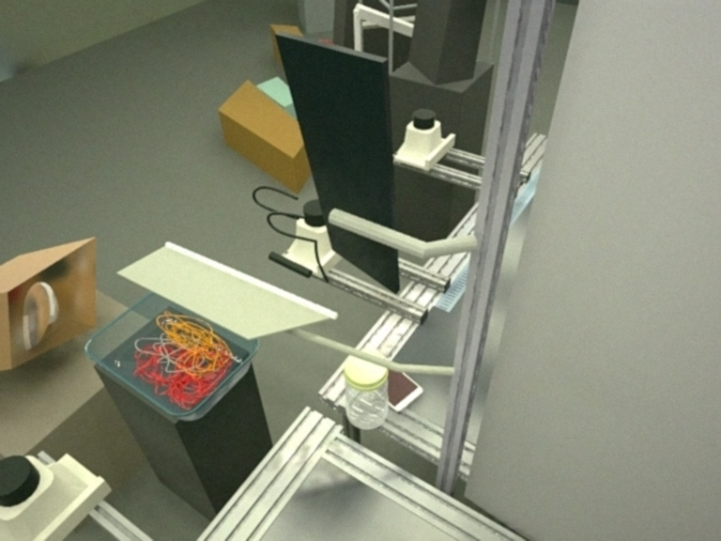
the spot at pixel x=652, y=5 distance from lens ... 42.1cm.
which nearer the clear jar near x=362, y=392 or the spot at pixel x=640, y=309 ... The spot at pixel x=640, y=309.
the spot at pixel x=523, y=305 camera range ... 67.4cm.
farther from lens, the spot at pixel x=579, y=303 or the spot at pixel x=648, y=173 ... The spot at pixel x=579, y=303.
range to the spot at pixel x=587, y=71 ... 47.6cm.
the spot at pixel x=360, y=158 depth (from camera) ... 58.1cm.
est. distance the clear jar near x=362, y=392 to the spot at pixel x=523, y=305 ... 40.2cm.
